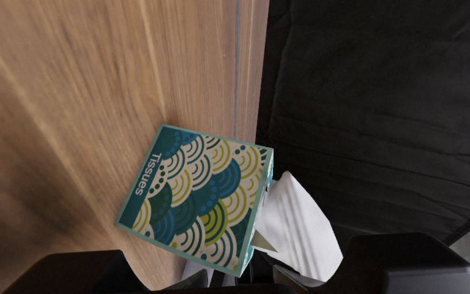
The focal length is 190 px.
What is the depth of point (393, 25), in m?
0.486
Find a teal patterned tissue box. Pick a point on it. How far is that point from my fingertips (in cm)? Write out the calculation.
Where the fingertips would meet: pixel (240, 272), depth ≈ 14.1 cm
Teal patterned tissue box: pixel (217, 188), depth ≈ 18.2 cm
Forward = object depth - fingertip depth = 18.2 - 14.1 = 4.1 cm
Right of the fingertips ≈ -2.0 cm
Down from the fingertips ≈ -5.2 cm
Total distance = √(forward² + right² + down²) = √(4.1² + (-2.0)² + (-5.2)²) = 6.9 cm
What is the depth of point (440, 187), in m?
0.670
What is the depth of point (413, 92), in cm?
55.1
